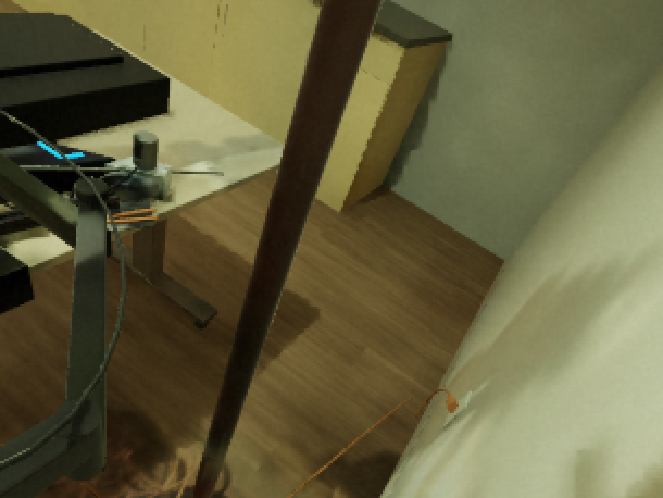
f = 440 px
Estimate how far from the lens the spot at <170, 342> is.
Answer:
1506 mm
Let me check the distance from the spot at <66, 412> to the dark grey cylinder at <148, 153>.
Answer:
725 mm
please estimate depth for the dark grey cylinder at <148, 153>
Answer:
864 mm
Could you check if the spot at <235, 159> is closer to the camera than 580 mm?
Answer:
no
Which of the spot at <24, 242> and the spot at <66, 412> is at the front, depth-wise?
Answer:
the spot at <66, 412>
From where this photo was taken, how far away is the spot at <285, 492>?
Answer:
1214 mm
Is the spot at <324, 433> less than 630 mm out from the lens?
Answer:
no
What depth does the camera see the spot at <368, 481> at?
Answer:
1323 mm
